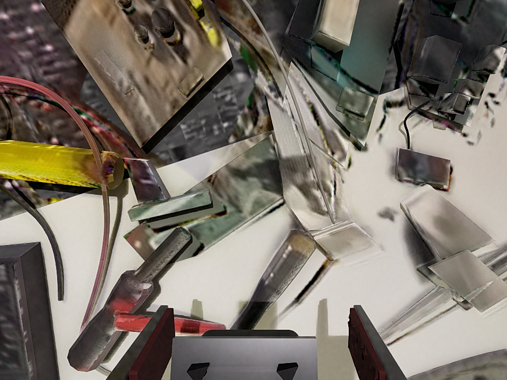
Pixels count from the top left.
- Checking alignment with point (8,358): does the arm go left or right?
- Point (8,358) is positioned to the gripper's left.
- How far ahead of the fingertips is the ribbon cables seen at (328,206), measured along the gripper's pointing direction?
- Projected onto the approach axis, the distance from the fingertips to the ribbon cables comes to 6.7 cm.
- Relative to my gripper, is the dark tapered handle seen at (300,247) on the left or the right?
- Relative to the gripper, the dark tapered handle is on the right.
- left or right to line up w/ the teal circuit board seen at (320,25)?
- With the gripper as reference, the teal circuit board seen at (320,25) sits to the right.
- Figure out if the end effector must move up or down in its own image frame to point at point (8,358).
- Per the wrist feed, pointing the jaws at point (8,358) needs a move down.
- To line the tool tip up with the dark tapered handle, do you move up or down in the image?
- To aim directly at the dark tapered handle, the end effector must shift, in its own camera frame, up.
